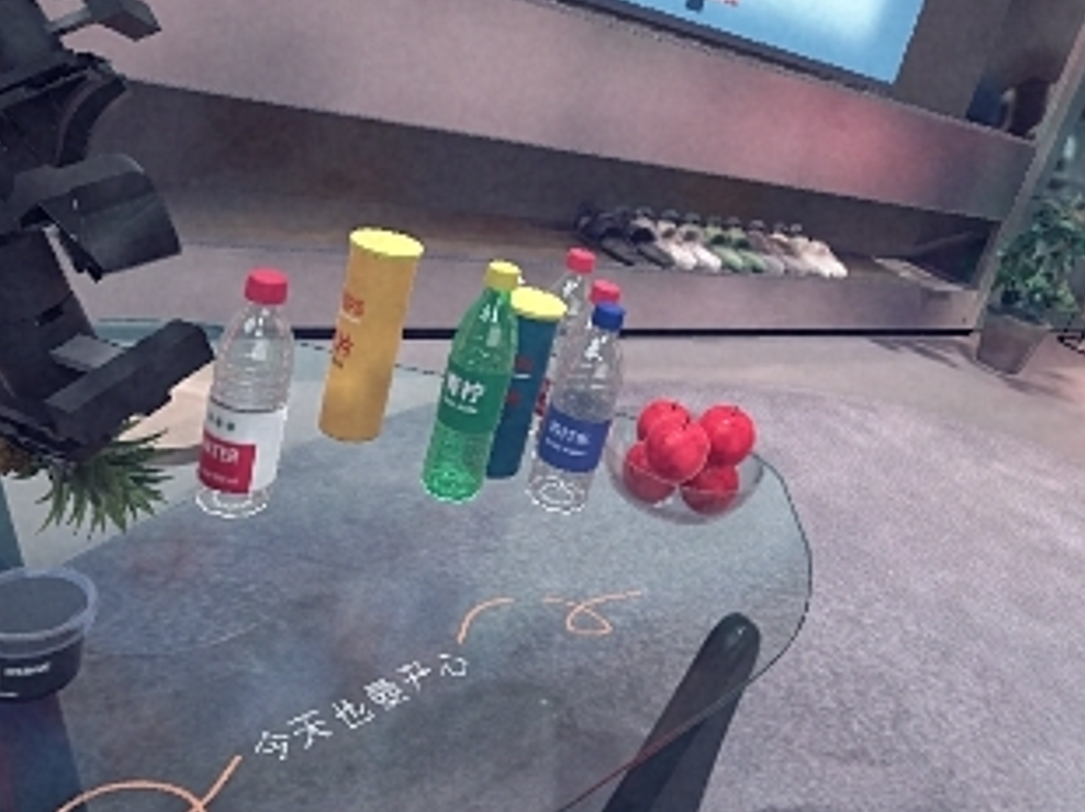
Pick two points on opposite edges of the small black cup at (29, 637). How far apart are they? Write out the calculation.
True span ≈ 8.4 cm
Opposite edges: (29, 567), (29, 703)
Span in pixels = 703 − 567 = 136 px
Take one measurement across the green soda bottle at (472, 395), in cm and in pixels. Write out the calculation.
True span ≈ 22.1 cm
Opposite edges: (446, 499), (499, 290)
Span in pixels = √((499 − 446)² + (499 − 290)²) = 216 px
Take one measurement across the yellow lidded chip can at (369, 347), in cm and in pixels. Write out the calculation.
True span ≈ 6.6 cm
Opposite edges: (332, 340), (398, 353)
Span in pixels = √((398 − 332)² + (353 − 340)²) = 67 px
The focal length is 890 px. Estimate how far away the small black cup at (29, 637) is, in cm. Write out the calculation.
Depth = focal length × true span / span in pixels = 890 × 8.4 / 136 = 55.0 cm
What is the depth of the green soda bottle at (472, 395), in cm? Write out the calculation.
Depth = focal length × true span / span in pixels = 890 × 22.1 / 216 = 91.1 cm
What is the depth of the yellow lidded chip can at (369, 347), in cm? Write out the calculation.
Depth = focal length × true span / span in pixels = 890 × 6.6 / 67 = 87.7 cm
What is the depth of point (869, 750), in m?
1.299
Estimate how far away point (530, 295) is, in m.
0.946
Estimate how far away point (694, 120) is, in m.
2.384
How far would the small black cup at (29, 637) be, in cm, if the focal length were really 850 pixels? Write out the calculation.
Depth = focal length × true span / span in pixels = 850 × 8.4 / 136 = 52.5 cm
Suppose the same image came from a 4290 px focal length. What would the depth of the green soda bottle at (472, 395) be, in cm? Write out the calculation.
Depth = focal length × true span / span in pixels = 4290 × 22.1 / 216 = 438.9 cm
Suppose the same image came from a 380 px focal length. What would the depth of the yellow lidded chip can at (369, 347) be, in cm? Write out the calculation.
Depth = focal length × true span / span in pixels = 380 × 6.6 / 67 = 37.4 cm
